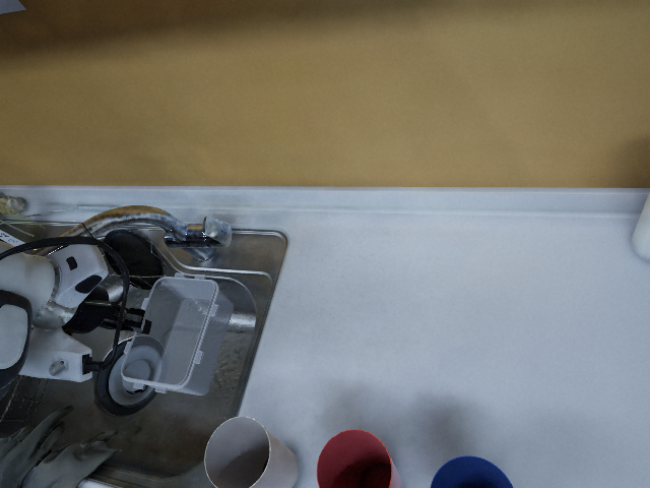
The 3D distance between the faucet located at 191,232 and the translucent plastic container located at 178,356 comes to 0.233 metres.
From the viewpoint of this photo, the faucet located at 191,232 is 0.958 metres away.
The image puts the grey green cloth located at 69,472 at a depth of 0.862 metres.
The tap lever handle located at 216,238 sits 0.908 metres from the camera.
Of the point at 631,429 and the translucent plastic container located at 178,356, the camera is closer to the point at 631,429.
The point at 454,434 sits 0.719 metres from the camera.
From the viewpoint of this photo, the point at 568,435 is 0.677 metres away.
